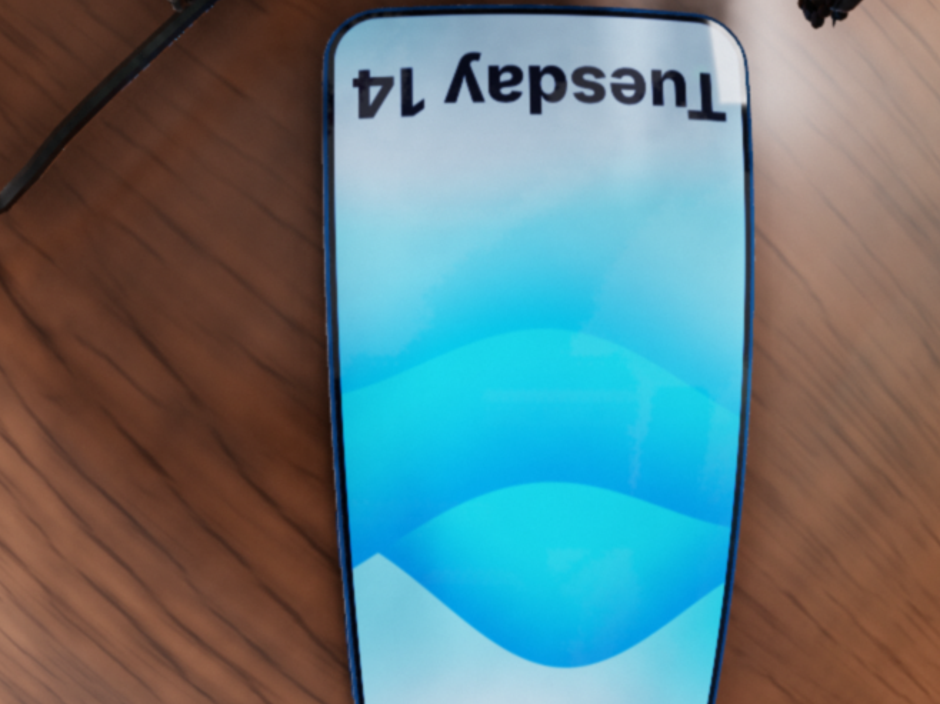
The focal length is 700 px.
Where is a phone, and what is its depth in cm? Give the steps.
Location: (516, 527)
Edges: (330, 399), (749, 399)
Apparent span = 749 − 330 = 419 px
True span ≈ 7.5 cm
Distance from the camera = focal length × true span ÷ apparent span = 700 × 7.5 ÷ 419 = 12.5 cm
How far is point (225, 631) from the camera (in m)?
0.139
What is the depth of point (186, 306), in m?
0.127
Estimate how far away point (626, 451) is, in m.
0.122
